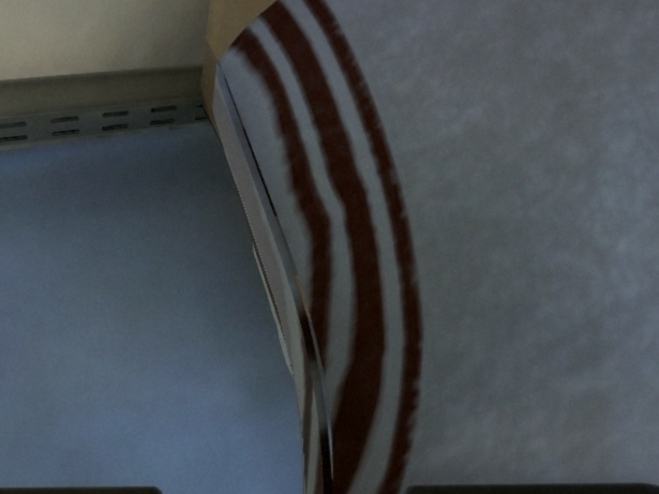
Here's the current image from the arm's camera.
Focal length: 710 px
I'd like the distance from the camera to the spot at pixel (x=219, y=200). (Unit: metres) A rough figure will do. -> 0.49 metres.
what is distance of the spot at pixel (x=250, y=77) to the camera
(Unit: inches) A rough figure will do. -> 6 inches.
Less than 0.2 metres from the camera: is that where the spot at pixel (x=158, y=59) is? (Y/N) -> N.
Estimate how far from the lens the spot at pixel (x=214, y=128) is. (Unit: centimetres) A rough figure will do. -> 46 centimetres.
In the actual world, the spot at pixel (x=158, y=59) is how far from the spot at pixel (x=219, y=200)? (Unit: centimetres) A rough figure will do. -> 10 centimetres.
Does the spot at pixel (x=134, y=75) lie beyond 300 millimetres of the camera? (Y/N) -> Y.
